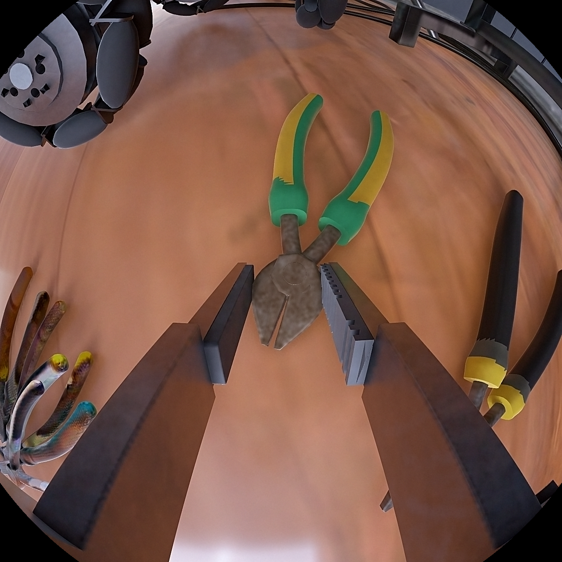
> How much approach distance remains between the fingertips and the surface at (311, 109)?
5.4 centimeters
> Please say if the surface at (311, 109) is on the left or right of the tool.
right
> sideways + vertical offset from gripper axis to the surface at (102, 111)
left 12.8 centimeters; up 10.7 centimeters
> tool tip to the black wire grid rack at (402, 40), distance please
38.1 centimeters
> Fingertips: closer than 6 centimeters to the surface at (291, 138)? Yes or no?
no
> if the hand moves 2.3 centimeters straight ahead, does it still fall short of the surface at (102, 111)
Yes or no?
yes
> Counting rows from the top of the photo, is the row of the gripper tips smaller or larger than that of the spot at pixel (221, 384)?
smaller
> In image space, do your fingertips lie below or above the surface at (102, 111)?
below
